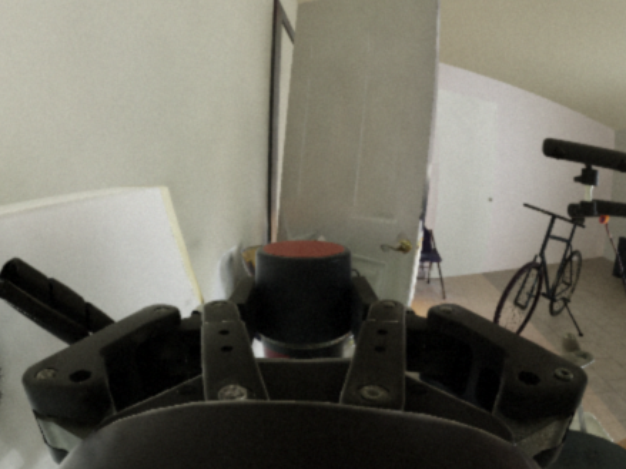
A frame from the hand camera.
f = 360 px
Q: Note to self: check how much farther pixel 81,375 is from the camera than pixel 200,421. A rough figure will do. Write numbers in words.
A: Four centimetres
Q: what's the real distance pixel 429,362 to pixel 307,250
A rough figure will do. Write numbers in words.
A: Seven centimetres
Q: Need the closer of pixel 129,401 and pixel 307,250 to the camera.
A: Pixel 129,401
Q: What distance separates pixel 200,421 from pixel 129,401? A rough figure will do. Write numbers in words.
A: Eight centimetres
Q: Please tell me the depth of pixel 283,341 as seen from the camera. A rough figure will do. Write numbers in words.
A: Fourteen centimetres
Q: How far is pixel 429,362 from where the picture was taken? A rough figure will do. Write numbers in words.
A: Eleven centimetres
Q: how far away is pixel 134,348 from the camera in this shot
A rough figure will do. Write numbers in words.
A: Nine centimetres
